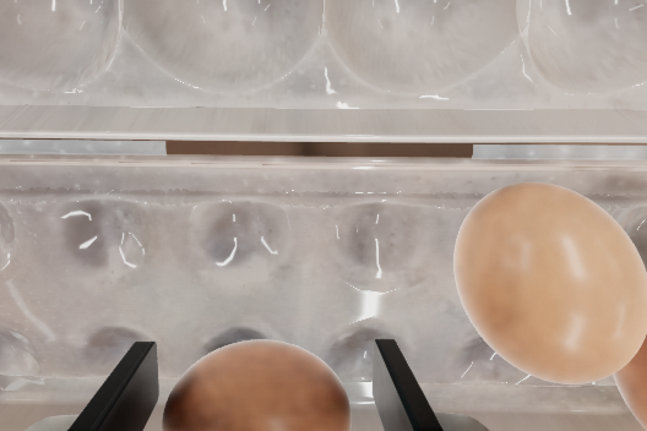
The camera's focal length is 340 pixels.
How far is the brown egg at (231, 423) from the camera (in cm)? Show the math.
True span ≈ 5.6 cm
Opposite edges: (161, 423), (351, 423)
Apparent span = 351 - 161 = 190 px
Depth = focal length × true span / apparent span = 340 × 5.6 / 190 = 10.0 cm
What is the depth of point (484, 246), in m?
0.086
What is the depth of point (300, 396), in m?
0.094
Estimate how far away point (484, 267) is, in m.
0.086
